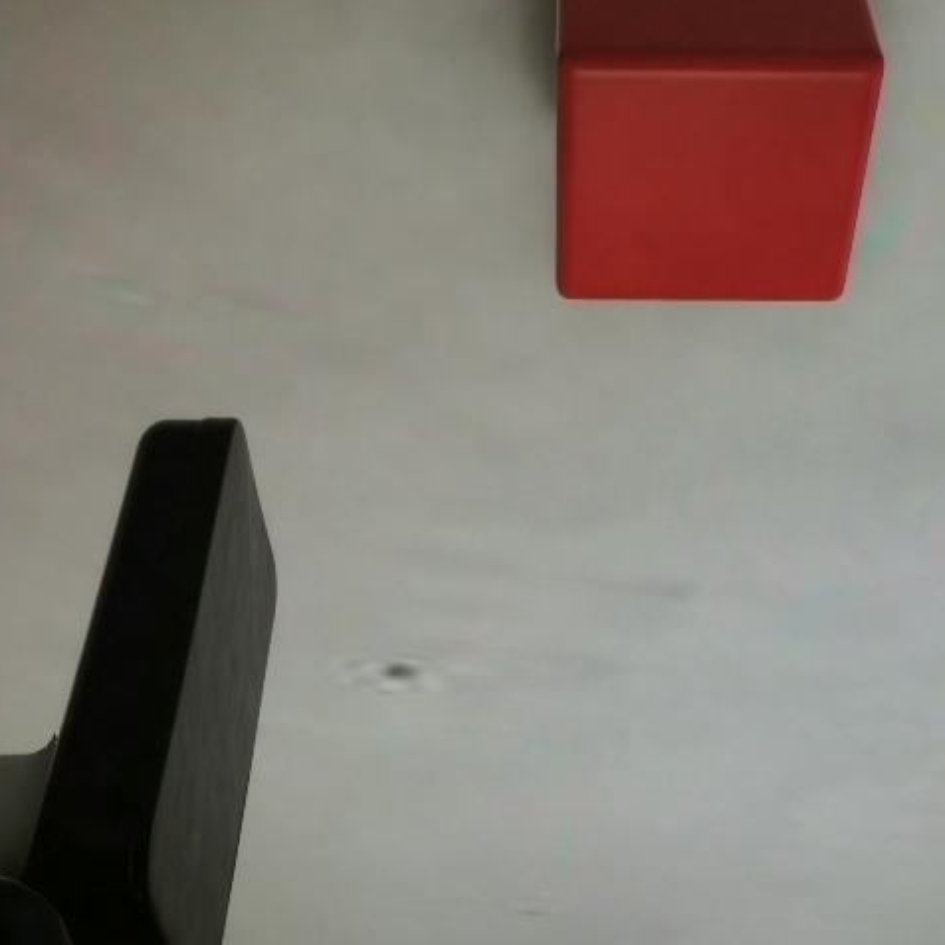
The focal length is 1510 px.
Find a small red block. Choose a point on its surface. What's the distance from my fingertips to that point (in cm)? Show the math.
Where the fingertips would meet: at (642, 444), depth ≈ 12.2 cm
Small red block: at (654, 161), depth ≈ 14.0 cm
Forward = object depth - fingertip depth = 14.0 - 12.2 = 1.8 cm
Right of the fingertips ≈ 0.2 cm
Down from the fingertips ≈ -2.5 cm
Distance = √(forward² + right² + down²) = √(1.8² + 0.2² + (-2.5)²) = 3.1 cm
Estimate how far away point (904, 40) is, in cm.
16.5
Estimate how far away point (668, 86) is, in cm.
13.4
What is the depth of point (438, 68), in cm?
16.7
